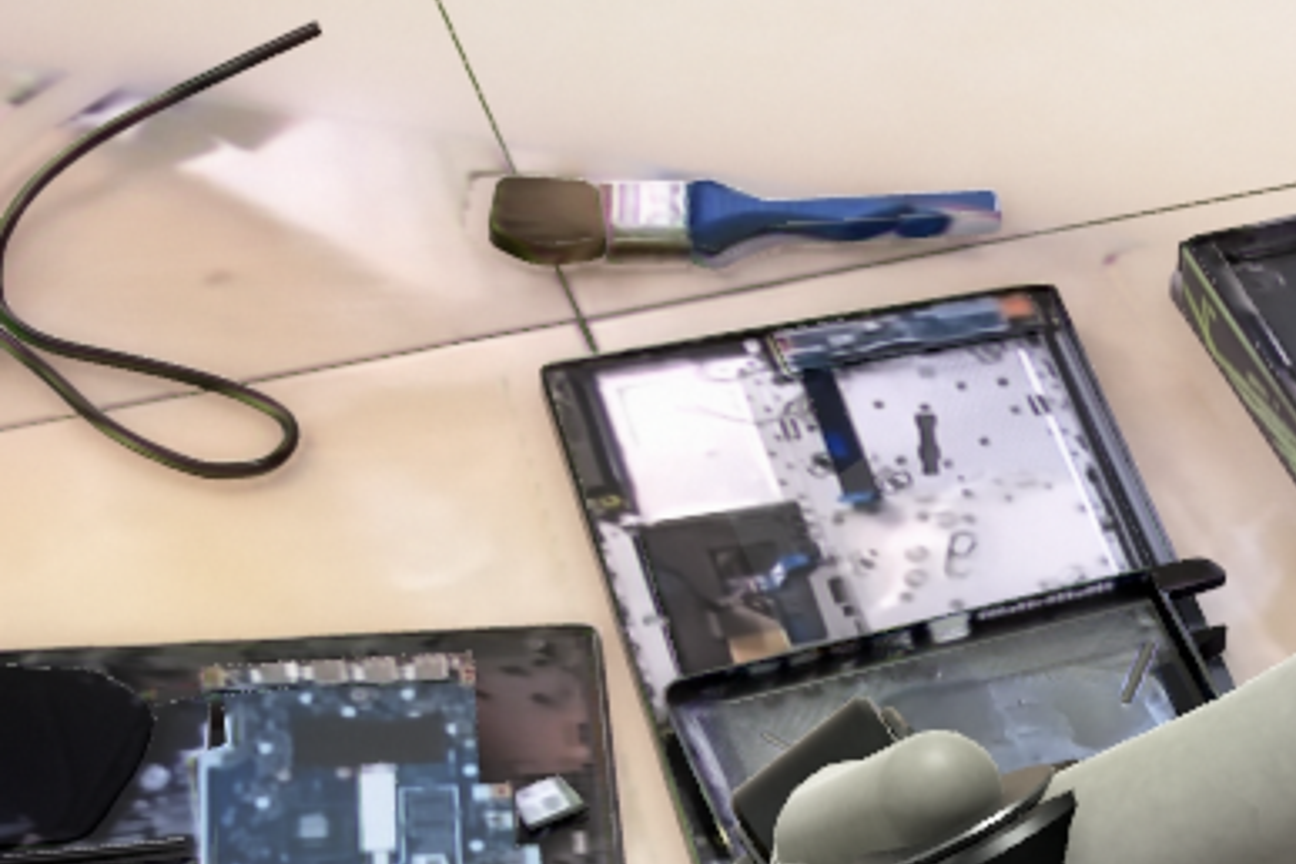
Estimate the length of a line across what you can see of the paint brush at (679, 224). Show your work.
Actual size ≈ 20.3 cm
Edges: (489, 217), (947, 234)
Size in the image = sqrt((947 - 489)^2 + (234 - 217)^2) = 458 px
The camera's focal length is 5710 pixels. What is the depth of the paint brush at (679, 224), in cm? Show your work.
Depth = focal length * actual size / size in the image = 5710 * 20.3 / 458 = 253.1 cm
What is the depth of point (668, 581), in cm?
234.7
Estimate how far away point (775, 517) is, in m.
2.38
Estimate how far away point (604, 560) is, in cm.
235.1
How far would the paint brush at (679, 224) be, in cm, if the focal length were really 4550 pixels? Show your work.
Depth = focal length * actual size / size in the image = 4550 * 20.3 / 458 = 201.7 cm
